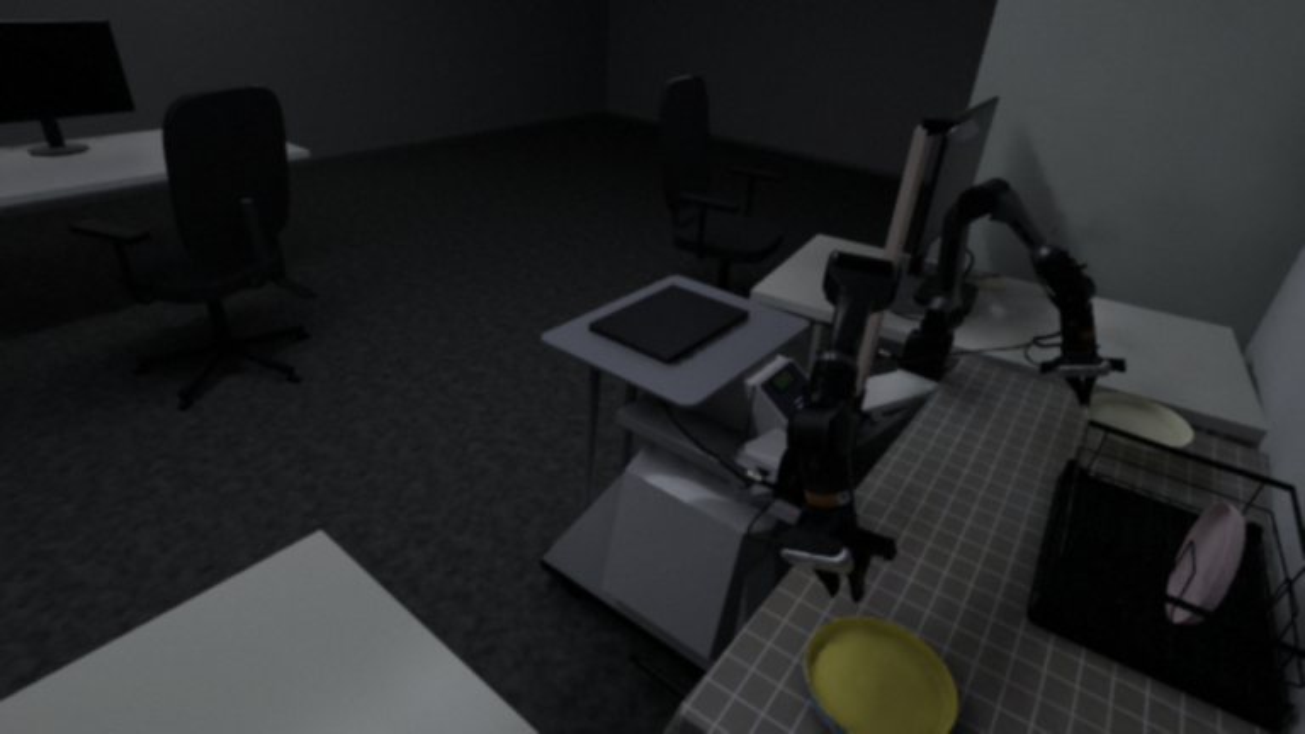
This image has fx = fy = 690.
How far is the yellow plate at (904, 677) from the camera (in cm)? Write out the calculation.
True size ≈ 18.2 cm
Edges: (805, 675), (951, 675)
Size in pixels = 951 − 805 = 146 px
Distance from the camera = focal length × true size / size in pixels = 690 × 18.2 / 146 = 86.0 cm
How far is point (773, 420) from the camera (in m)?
1.43
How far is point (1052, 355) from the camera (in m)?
1.72
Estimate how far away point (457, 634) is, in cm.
177.2
